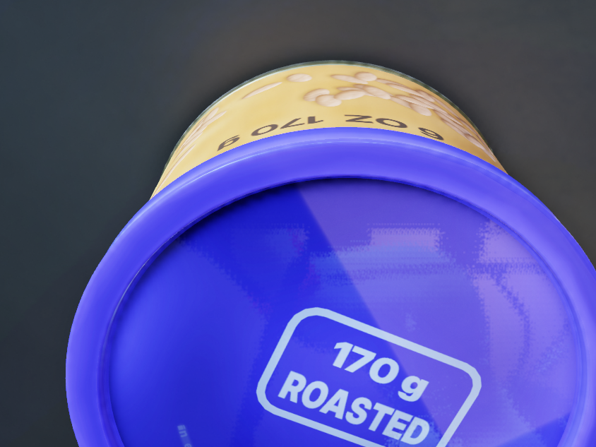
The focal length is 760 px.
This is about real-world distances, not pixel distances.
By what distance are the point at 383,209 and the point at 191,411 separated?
4.6 cm

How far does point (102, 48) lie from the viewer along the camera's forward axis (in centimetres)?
16.3

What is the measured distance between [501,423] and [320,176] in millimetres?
53

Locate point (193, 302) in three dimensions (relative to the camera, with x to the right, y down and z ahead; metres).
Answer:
(-0.016, 0.012, 0.116)

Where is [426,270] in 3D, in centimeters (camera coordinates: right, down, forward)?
(1.9, 0.7, 11.3)

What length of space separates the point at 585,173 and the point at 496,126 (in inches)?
0.96

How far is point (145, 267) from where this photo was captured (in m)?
0.113

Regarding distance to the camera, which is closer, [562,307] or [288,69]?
[562,307]

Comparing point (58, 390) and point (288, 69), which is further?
point (58, 390)

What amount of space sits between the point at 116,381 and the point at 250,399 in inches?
0.84

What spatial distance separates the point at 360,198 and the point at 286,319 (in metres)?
0.023

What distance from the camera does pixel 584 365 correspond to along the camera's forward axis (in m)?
0.118

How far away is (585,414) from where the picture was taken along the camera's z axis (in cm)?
12.0

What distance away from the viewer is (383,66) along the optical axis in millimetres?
163

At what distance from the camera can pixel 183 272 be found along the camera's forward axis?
0.373ft

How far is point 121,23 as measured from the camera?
16.0 centimetres

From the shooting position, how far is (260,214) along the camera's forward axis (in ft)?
0.360

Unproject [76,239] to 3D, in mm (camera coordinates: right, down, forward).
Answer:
(-52, 4, 181)

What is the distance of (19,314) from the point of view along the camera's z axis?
0.620ft

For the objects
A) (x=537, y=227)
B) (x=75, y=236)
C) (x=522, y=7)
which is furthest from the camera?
(x=75, y=236)

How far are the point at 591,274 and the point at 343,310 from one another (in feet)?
0.121

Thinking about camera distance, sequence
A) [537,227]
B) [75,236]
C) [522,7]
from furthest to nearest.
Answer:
[75,236] > [522,7] > [537,227]

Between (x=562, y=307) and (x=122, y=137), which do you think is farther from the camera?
(x=122, y=137)
